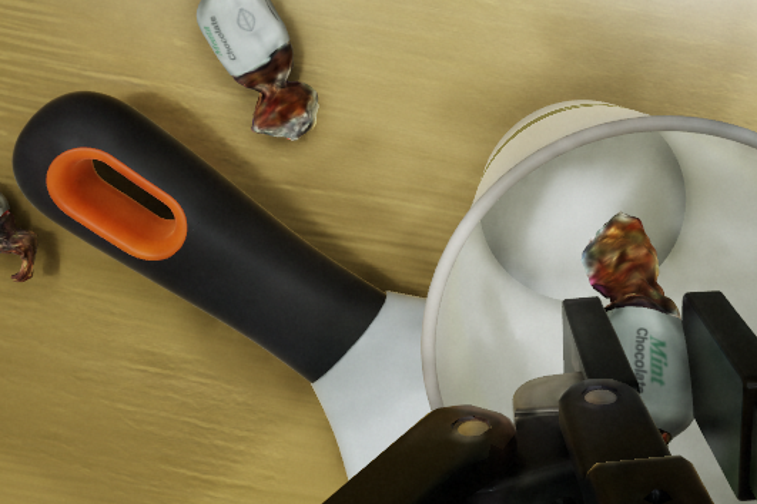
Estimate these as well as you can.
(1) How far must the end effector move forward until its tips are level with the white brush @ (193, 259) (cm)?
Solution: Approx. 6.8 cm.
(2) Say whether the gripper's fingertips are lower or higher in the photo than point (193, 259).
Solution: Lower.
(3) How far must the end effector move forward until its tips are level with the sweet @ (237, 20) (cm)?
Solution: Approx. 9.1 cm.
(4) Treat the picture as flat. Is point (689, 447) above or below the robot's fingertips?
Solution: Below.
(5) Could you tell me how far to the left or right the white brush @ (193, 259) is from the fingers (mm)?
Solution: 103 mm to the left.
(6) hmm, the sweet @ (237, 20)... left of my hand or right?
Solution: Left.
